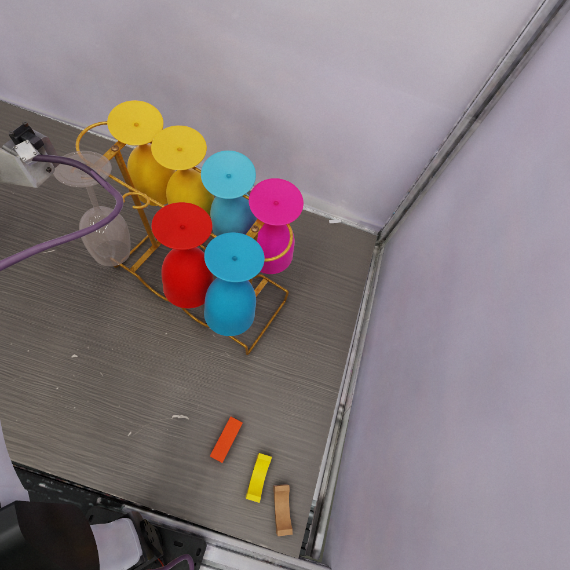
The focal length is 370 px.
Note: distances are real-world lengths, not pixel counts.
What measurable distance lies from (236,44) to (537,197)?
0.552 meters

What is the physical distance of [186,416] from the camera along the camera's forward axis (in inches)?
27.71

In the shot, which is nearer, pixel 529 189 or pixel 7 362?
pixel 529 189

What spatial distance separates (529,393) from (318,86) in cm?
60.4

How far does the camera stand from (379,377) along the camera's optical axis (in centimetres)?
71.5

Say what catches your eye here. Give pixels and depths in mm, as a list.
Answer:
- blue wine glass [236,258]: 484 mm
- orange red block [225,440]: 684 mm
- yellow block [259,467]: 676 mm
- gold wine glass rack [120,161]: 547 mm
- red wine glass [189,222]: 495 mm
- brown block [282,505]: 658 mm

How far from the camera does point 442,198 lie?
27.27 inches

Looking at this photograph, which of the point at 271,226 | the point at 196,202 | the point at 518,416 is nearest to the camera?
the point at 518,416

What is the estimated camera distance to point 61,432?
66.3cm

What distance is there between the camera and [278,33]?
630 millimetres

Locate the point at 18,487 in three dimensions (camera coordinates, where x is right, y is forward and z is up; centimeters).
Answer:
(-19.1, 26.8, -14.5)

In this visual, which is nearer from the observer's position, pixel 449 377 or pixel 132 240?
pixel 449 377

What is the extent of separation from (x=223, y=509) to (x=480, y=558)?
0.457m

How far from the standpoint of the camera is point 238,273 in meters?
0.468

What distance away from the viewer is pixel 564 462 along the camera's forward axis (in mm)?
274

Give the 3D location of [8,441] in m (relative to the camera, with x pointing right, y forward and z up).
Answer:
(-0.476, 0.646, -0.269)

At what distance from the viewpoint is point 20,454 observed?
2.101 ft

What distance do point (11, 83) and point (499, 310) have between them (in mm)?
1145
